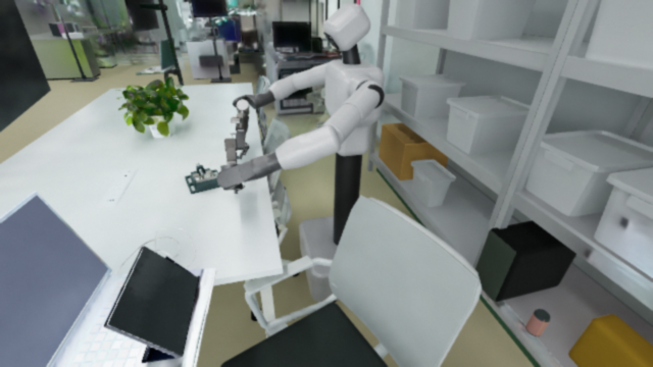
<question>From the chair at (394,277), how far is the bench vise at (206,184)?</question>
<answer>0.82 m</answer>
<question>From the green potted plant at (142,111), how far is the surface at (337,24)?</question>
<answer>1.12 m</answer>
<question>From the tablet at (150,289), how far is the white power socket strip at (123,184)?</question>
<answer>0.89 m</answer>
<question>From the surface at (309,320), how far is the surface at (322,297)?</question>
<answer>0.52 m</answer>
<question>From the surface at (50,152), how far is the surface at (162,242)?</question>
<answer>1.09 m</answer>
